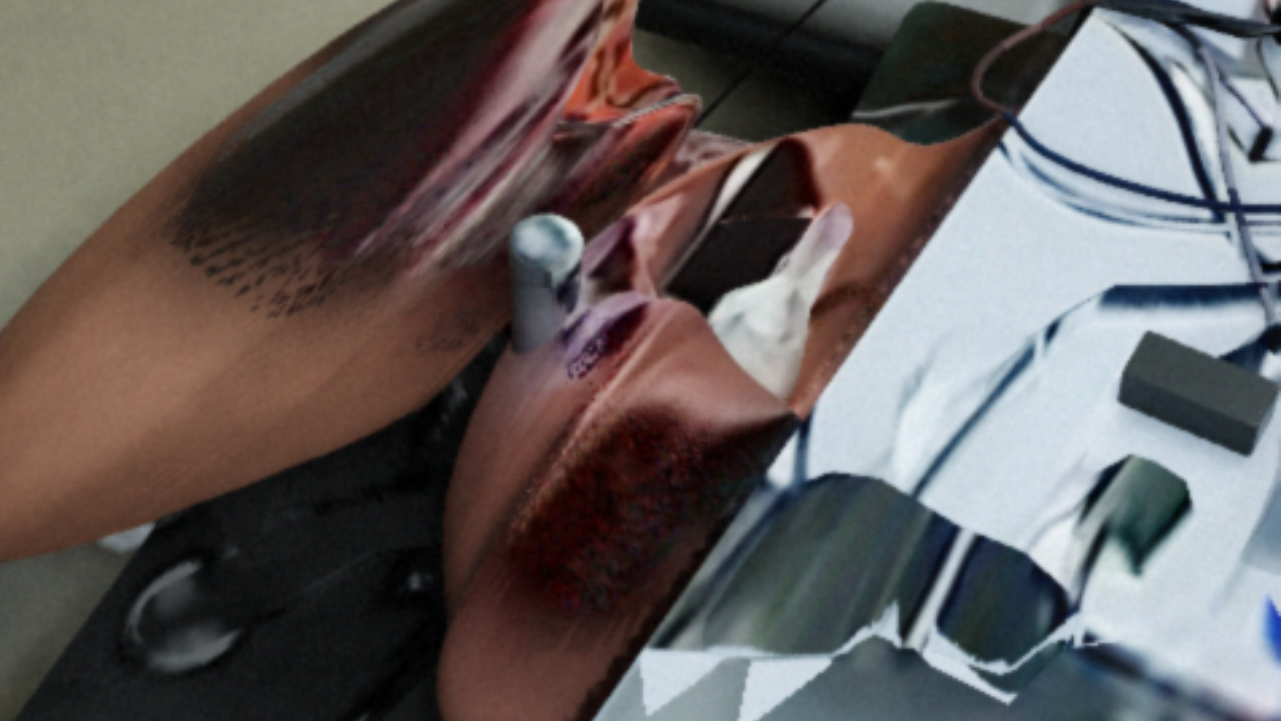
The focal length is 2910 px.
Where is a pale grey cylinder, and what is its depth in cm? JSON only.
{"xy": [555, 246], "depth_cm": 224.8}
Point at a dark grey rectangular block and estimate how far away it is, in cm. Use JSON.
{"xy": [1172, 391], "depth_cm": 196.6}
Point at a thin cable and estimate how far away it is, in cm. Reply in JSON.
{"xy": [997, 52], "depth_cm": 226.2}
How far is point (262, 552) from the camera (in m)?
2.332
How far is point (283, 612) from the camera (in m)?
2.292
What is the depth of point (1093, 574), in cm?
190.6
